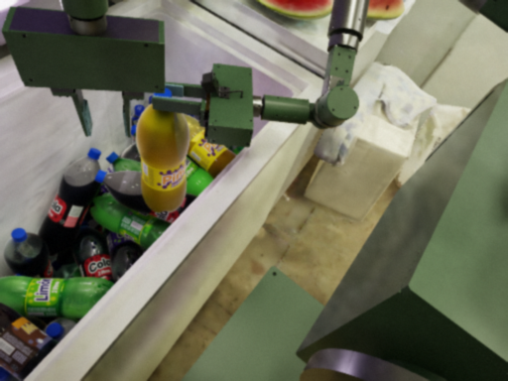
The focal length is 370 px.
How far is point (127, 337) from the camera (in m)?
0.548
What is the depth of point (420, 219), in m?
0.269
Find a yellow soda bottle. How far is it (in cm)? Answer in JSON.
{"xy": [162, 191], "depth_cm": 76.0}
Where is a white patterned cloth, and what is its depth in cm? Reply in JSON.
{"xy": [395, 104], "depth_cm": 133.1}
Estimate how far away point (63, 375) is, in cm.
45.0
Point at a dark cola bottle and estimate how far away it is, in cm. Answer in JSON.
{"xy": [73, 193], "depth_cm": 95.3}
